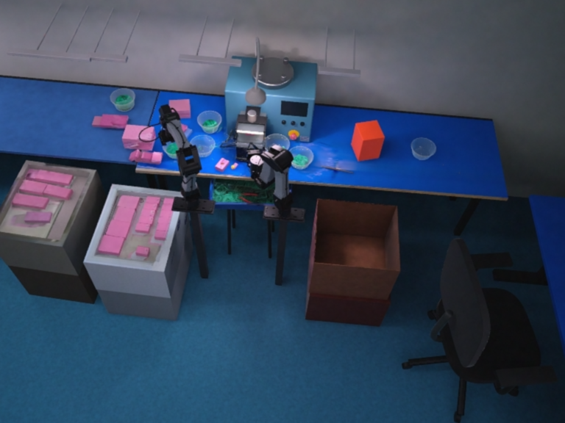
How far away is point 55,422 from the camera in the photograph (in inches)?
110.20

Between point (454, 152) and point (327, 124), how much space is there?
0.73m

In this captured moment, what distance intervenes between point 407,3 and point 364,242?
131.1 cm

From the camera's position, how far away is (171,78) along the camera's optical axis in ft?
10.33

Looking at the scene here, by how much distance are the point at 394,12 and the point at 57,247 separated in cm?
204.9

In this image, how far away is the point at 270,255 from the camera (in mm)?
3386

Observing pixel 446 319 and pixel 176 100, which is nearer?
pixel 446 319

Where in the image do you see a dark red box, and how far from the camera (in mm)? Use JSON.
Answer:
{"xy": [376, 308], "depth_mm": 2975}

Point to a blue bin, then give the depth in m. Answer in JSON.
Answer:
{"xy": [219, 204], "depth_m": 2.815}

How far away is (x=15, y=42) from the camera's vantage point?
3.03 meters

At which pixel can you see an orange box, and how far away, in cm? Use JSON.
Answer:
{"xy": [368, 149], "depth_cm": 286.9}

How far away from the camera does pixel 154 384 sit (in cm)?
293.3

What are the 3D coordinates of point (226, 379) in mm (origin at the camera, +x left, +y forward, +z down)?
(307, 2965, 930)

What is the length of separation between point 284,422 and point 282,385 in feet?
0.65

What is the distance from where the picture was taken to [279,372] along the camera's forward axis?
9.838 feet

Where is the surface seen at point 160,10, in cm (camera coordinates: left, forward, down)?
(63.1, 277.7, -104.2)

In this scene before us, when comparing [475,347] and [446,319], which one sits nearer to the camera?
[475,347]

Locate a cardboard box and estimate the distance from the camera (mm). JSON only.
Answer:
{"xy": [357, 261], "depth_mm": 3055}

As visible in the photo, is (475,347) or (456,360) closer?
(475,347)

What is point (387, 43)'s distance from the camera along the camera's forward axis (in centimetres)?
282.7

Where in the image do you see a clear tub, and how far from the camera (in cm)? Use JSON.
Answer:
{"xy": [308, 155], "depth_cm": 291.3}

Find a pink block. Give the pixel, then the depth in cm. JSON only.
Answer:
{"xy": [34, 201], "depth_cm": 283.4}

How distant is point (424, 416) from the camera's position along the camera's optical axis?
289.4 cm
